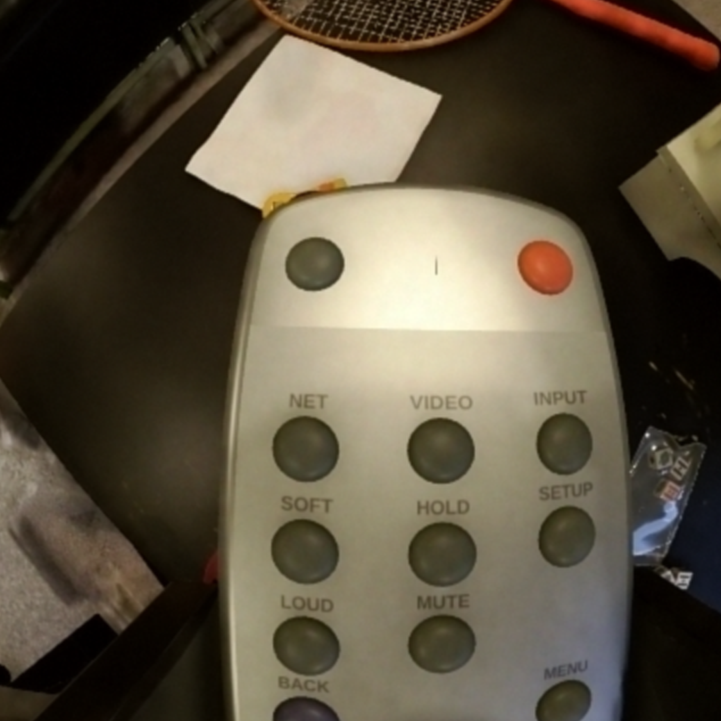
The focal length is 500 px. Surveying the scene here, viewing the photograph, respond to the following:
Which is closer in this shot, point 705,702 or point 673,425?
point 705,702

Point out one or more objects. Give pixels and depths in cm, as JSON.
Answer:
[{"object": "orange badminton racket", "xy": [671, 41], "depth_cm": 36.0}, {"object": "white napkin", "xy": [325, 93], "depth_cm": 39.4}, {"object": "silver remote", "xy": [448, 554], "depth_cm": 4.8}]

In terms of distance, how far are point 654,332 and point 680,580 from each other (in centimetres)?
22.3

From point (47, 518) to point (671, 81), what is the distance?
1.164m

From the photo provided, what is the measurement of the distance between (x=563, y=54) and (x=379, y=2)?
18.9cm

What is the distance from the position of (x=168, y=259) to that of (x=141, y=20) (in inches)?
20.02

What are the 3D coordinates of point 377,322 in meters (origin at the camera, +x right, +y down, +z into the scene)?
(0.002, -0.004, 0.056)

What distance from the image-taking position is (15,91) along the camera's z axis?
514mm

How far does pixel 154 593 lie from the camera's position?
0.785 meters

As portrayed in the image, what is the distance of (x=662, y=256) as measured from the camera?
1.243ft

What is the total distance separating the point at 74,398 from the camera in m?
0.394

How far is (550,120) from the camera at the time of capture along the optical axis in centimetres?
38.8

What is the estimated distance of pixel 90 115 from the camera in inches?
26.46

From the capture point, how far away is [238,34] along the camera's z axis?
2.662 ft

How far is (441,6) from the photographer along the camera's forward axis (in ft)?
1.303

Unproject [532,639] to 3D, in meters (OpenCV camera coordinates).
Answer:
(0.018, 0.031, 0.047)

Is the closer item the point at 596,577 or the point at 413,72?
the point at 596,577
